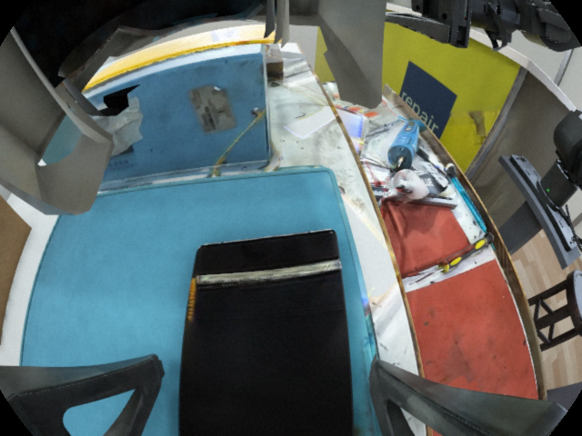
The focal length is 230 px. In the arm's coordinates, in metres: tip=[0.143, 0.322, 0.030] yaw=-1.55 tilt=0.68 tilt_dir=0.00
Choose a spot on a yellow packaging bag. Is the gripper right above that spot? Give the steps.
Yellow packaging bag: pixel (238, 37)
Where the gripper would land: (261, 377)
Offset right in the image ≈ -0.028 m
Offset up in the image ≈ 0.188 m
Image right, in the arm's axes = (cos(yaw), sin(yaw)) = (cos(-1.55), sin(-1.55)) = (0.021, -1.000)
Image up, in the arm's axes = (-sin(yaw), cos(yaw)) = (1.000, 0.021)
Move = offset right × image right + offset up × image up = -0.028 × (0.021, -1.000) + 0.188 × (1.000, 0.021) = (0.187, 0.032) m
New position = tip + move = (0.143, 0.322) + (0.187, 0.032) = (0.330, 0.354) m
Distance to move = √(0.187² + 0.032²) = 0.190 m
Lined up (within 0.02 m)? 0.190 ≥ 0.02, so no
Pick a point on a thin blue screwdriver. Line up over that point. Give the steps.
Thin blue screwdriver: pixel (451, 169)
Where the gripper would land: (261, 377)
Offset right in the image ≈ 0.222 m
Offset up in the image ≈ 0.206 m
Image right, in the arm's axes = (cos(yaw), sin(yaw)) = (cos(-1.55), sin(-1.55)) = (0.021, -1.000)
Image up, in the arm's axes = (-sin(yaw), cos(yaw)) = (1.000, 0.021)
Move = offset right × image right + offset up × image up = 0.222 × (0.021, -1.000) + 0.206 × (1.000, 0.021) = (0.211, -0.218) m
New position = tip + move = (0.143, 0.322) + (0.211, -0.218) = (0.354, 0.104) m
Distance to move = √(0.211² + (-0.218)²) = 0.303 m
Lined up before moving (within 0.02 m)? 0.303 ≥ 0.02, so no
